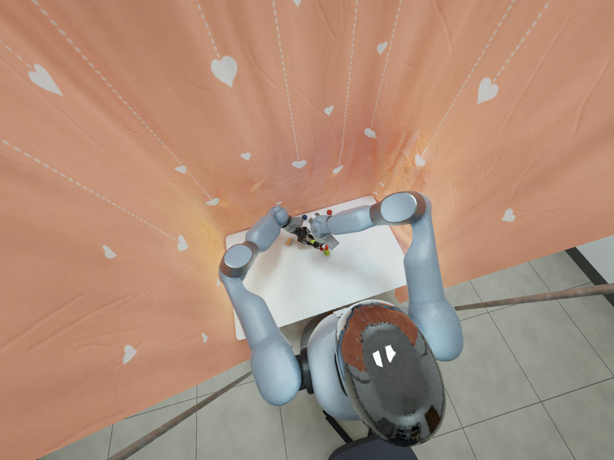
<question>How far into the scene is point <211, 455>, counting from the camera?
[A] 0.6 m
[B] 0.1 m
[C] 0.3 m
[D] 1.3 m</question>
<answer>[D] 1.3 m</answer>
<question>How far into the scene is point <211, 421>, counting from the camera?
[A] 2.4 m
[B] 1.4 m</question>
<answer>[B] 1.4 m</answer>
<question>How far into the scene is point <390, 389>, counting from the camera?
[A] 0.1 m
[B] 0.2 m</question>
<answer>[B] 0.2 m</answer>
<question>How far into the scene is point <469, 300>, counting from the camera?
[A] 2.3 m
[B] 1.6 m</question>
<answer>[B] 1.6 m</answer>
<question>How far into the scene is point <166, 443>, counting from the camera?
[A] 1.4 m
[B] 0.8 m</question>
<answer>[A] 1.4 m</answer>
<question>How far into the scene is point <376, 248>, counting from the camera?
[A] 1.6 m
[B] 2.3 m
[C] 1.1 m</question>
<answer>[C] 1.1 m</answer>
